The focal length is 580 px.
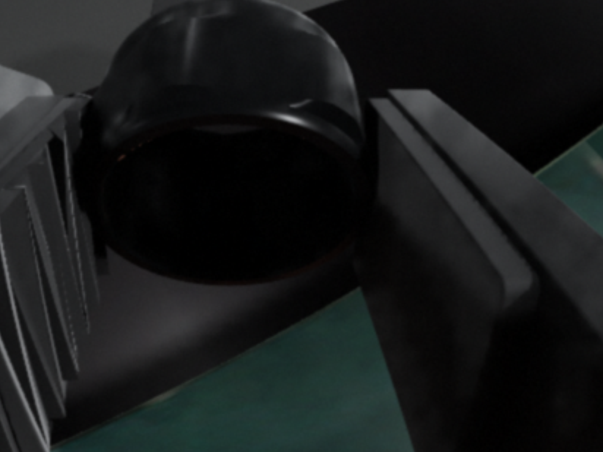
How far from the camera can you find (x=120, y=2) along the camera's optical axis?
4.937 ft

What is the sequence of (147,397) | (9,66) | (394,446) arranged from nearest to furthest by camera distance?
(394,446) < (147,397) < (9,66)

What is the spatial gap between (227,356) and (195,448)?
797mm

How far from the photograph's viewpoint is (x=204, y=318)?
1.07m

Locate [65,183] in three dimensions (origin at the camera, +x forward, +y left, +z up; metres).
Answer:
(0.061, 0.027, 0.004)

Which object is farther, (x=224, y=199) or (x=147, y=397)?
(x=147, y=397)

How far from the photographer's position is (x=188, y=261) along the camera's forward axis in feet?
0.29

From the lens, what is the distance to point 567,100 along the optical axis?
1.51 m

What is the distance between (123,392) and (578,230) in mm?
1037

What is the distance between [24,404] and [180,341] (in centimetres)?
103.4

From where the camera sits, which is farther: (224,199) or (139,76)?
(224,199)

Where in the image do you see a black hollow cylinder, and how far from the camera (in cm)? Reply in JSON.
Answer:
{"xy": [138, 182], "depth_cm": 8.7}

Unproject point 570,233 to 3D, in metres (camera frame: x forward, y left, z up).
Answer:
(0.043, -0.021, -0.001)

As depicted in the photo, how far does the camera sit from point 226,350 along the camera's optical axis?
1047 mm

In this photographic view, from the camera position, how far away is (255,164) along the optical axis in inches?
3.86

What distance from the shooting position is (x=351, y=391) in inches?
11.22

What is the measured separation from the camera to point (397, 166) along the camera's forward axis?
6.4 cm

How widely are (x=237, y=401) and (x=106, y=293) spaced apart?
2.840 feet
